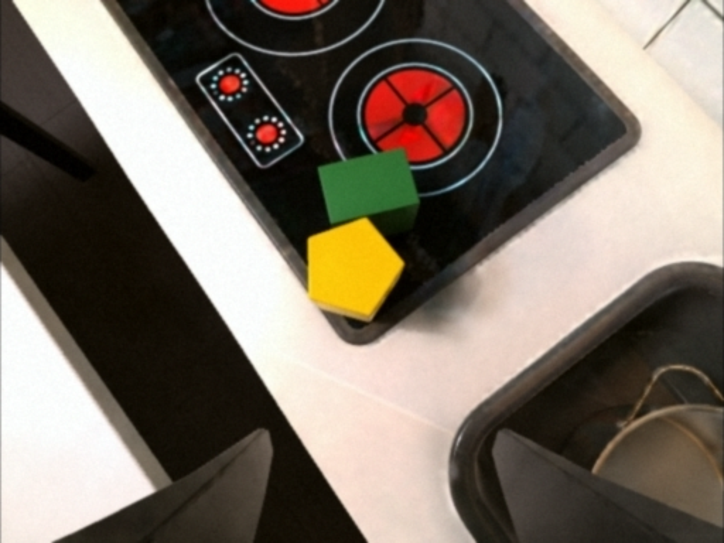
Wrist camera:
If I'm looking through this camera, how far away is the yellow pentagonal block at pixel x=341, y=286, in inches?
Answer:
6.3 inches
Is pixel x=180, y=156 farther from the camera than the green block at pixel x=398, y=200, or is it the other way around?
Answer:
Pixel x=180, y=156
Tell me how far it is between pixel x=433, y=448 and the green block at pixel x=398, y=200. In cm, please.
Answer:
11.6 centimeters
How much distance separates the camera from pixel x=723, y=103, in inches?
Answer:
8.3 inches
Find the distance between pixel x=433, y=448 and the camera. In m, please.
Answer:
0.190 meters
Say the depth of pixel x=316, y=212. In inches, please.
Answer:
8.2 inches
